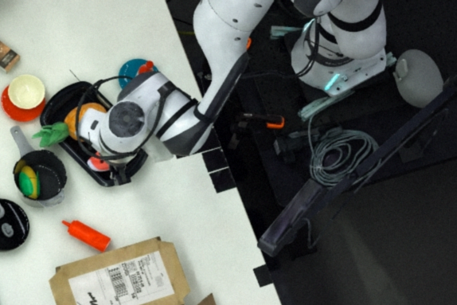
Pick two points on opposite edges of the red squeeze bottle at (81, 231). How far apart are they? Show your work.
True size ≈ 11.6 cm
Edges: (62, 221), (107, 245)
Size in the image = √((107 − 62)² + (245 − 221)²) = 51 px
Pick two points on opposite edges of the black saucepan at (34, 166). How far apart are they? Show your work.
True size ≈ 10.9 cm
Edges: (13, 167), (63, 165)
Size in the image = √((63 − 13)² + (167 − 165)²) = 50 px
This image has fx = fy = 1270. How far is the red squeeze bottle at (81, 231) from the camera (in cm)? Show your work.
Depth = focal length × true size ÷ size in the image = 1270 × 11.6 ÷ 51 = 288.9 cm
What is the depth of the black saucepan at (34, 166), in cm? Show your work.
Depth = focal length × true size ÷ size in the image = 1270 × 10.9 ÷ 50 = 276.9 cm
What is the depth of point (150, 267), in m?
2.696
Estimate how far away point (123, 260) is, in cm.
269.5
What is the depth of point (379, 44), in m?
2.575
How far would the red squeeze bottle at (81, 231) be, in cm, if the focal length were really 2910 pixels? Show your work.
Depth = focal length × true size ÷ size in the image = 2910 × 11.6 ÷ 51 = 661.9 cm
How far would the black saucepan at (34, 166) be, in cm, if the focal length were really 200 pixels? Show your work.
Depth = focal length × true size ÷ size in the image = 200 × 10.9 ÷ 50 = 43.6 cm
